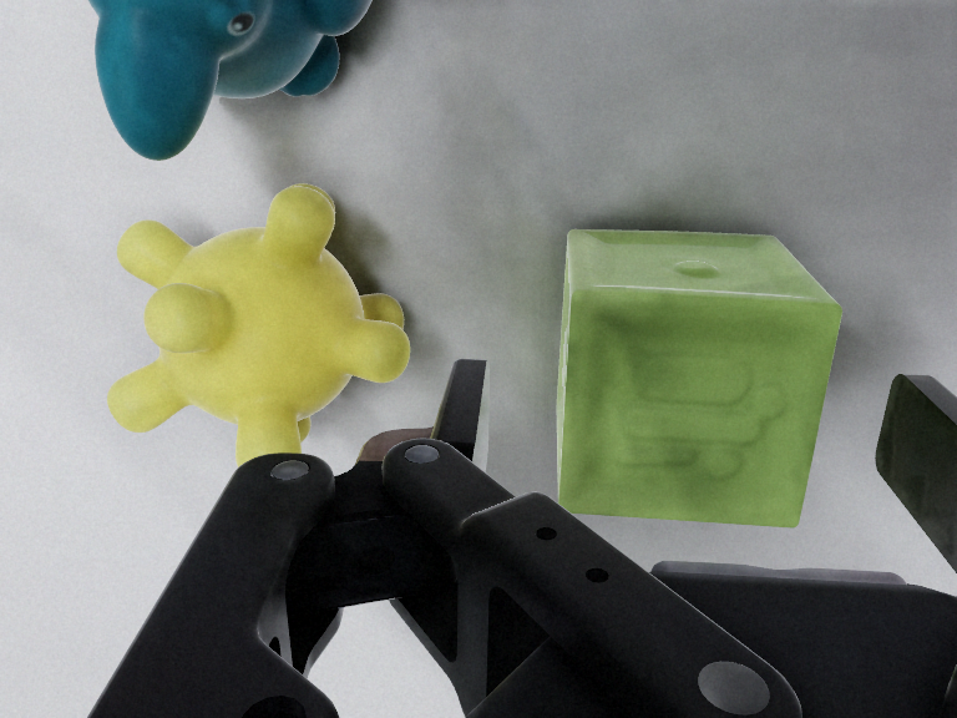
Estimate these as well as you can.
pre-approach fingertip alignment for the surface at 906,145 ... right by 6 cm, up by 4 cm
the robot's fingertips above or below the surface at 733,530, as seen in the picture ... above
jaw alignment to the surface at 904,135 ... right by 6 cm, up by 5 cm
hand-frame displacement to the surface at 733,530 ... right by 3 cm, down by 7 cm, forward by 5 cm
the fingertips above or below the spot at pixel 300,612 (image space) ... above
